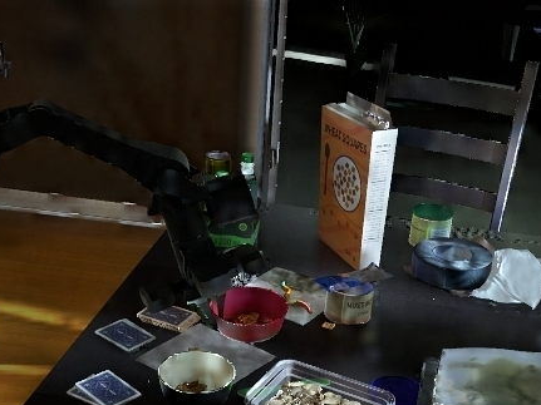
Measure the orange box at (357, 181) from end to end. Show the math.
Actual size ~ 33.7 cm
Edge pixels: (355, 268), (360, 97)
Size in pixels = sqrt((360 - 355)**2 + (268 - 97)**2) = 171 px
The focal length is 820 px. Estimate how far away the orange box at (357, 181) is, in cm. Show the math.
Depth = focal length * actual size / size in pixels = 820 * 33.7 / 171 = 161.6 cm
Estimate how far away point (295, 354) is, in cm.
137.6
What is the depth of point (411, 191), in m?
2.296
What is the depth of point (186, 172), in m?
1.121
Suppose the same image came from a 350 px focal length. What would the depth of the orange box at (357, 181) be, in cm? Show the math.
Depth = focal length * actual size / size in pixels = 350 * 33.7 / 171 = 69.0 cm
